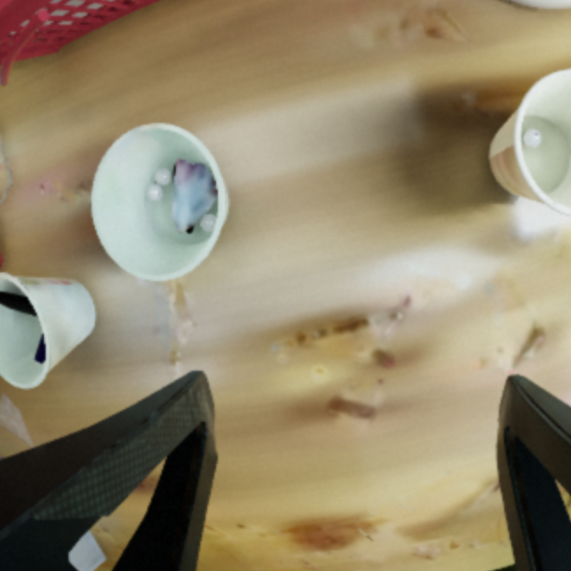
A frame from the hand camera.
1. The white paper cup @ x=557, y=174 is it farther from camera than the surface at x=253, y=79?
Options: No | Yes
No
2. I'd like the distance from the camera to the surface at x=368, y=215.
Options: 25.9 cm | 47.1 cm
25.9 cm
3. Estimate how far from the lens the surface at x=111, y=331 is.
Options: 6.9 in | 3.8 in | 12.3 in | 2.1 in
12.3 in
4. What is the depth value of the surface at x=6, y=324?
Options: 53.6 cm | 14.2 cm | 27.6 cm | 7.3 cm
27.6 cm
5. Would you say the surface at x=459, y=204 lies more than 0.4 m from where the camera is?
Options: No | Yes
No
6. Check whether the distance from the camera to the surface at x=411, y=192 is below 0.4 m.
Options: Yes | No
Yes
